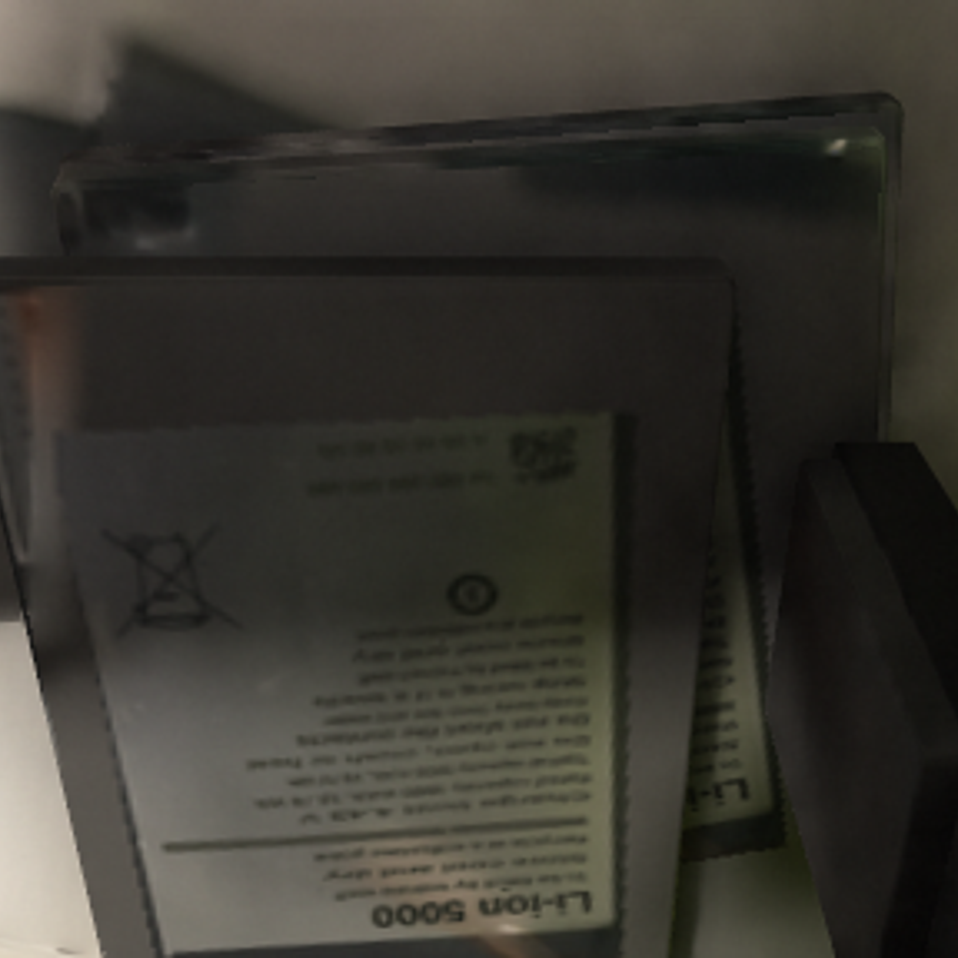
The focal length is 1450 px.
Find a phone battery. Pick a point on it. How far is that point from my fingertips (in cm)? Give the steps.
Where the fingertips would meet: pixel (331, 587), depth ≈ 12.6 cm
Phone battery: pixel (414, 627), depth ≈ 12.3 cm
Ahead = object depth − fingertip depth = 12.3 − 12.6 = -0.3 cm
Right of the fingertips ≈ 0.7 cm
Down from the fingertips ≈ 0.3 cm
Distance = √(ahead² + right² + down²) = √((-0.3)² + 0.7² + 0.3²) = 0.8 cm
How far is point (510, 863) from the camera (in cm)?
13.8
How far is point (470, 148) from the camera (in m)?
0.110
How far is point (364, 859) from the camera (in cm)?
13.7
